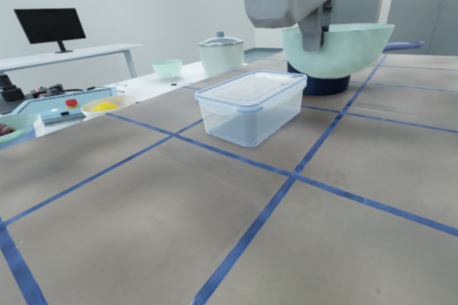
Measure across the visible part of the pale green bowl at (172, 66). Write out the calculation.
Real size ≈ 13.7 cm
Opposite edges: (153, 68), (181, 68)
Size in the image = 181 - 153 = 28 px
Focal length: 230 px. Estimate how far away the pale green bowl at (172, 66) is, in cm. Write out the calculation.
Depth = focal length · real size / size in the image = 230 · 13.7 / 28 = 112.5 cm
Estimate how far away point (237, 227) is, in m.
0.23
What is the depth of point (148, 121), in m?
0.48
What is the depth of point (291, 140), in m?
0.37
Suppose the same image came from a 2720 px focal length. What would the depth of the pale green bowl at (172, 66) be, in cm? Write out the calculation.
Depth = focal length · real size / size in the image = 2720 · 13.7 / 28 = 1330.9 cm
